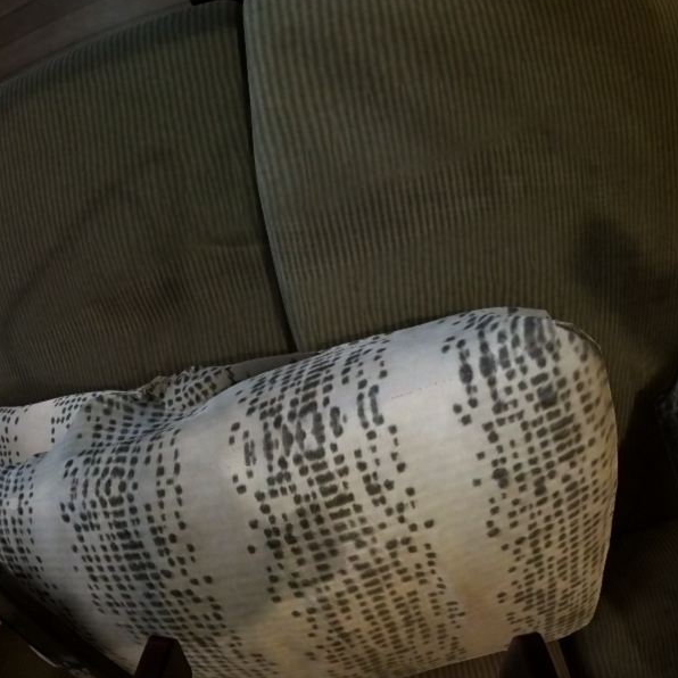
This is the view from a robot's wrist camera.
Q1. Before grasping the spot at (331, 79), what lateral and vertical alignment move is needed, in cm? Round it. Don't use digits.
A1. left: one centimetre and up: nineteen centimetres

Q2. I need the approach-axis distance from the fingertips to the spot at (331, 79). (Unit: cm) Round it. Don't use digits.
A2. twenty-four centimetres

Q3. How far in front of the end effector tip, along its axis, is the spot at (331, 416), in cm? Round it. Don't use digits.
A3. thirteen centimetres

